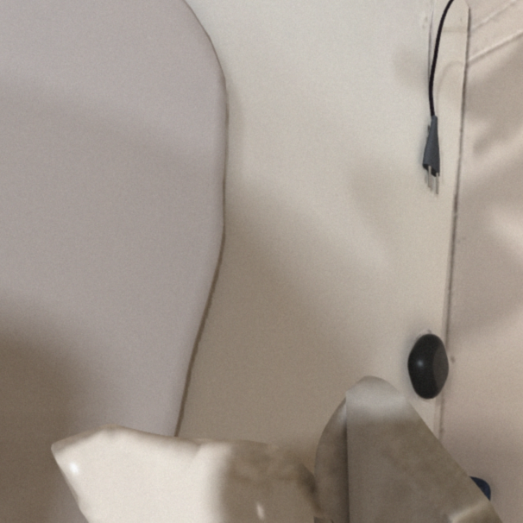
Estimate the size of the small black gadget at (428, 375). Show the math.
Real span ≈ 6.2 cm
Edges: (428, 333), (428, 399)
Span in pixels = 399 - 333 = 66 px
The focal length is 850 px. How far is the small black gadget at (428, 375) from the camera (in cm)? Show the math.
Depth = focal length * real span / span in pixels = 850 * 6.2 / 66 = 79.8 cm
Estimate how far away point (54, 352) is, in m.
0.404
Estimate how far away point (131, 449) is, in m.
0.273
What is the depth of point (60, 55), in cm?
41.8
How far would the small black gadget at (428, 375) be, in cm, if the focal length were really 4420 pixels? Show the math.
Depth = focal length * real span / span in pixels = 4420 * 6.2 / 66 = 415.2 cm
